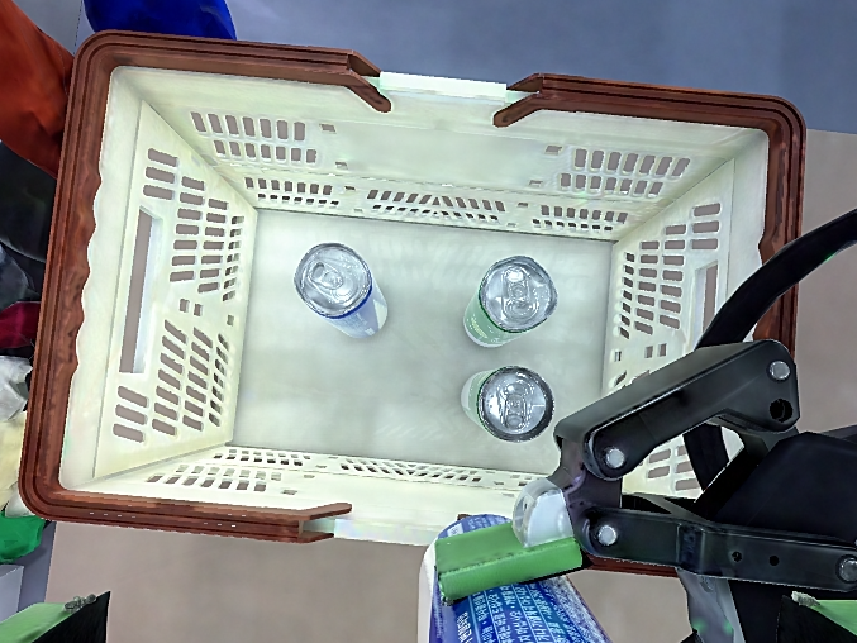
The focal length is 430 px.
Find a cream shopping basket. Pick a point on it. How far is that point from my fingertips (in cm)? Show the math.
Where the fingertips would meet: at (443, 628), depth ≈ 6.6 cm
Cream shopping basket: at (758, 153), depth ≈ 24.2 cm
Ahead = object depth - fingertip depth = 24.2 - 6.6 = 17.6 cm
Right of the fingertips ≈ 18.4 cm
Down from the fingertips ≈ -15.9 cm
Total distance = sqrt(ahead^2 + right^2 + down^2) = sqrt(17.6^2 + 18.4^2 + (-15.9)^2) = 30.0 cm
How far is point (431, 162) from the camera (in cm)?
30.6
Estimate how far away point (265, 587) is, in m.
0.418
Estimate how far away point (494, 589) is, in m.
0.107
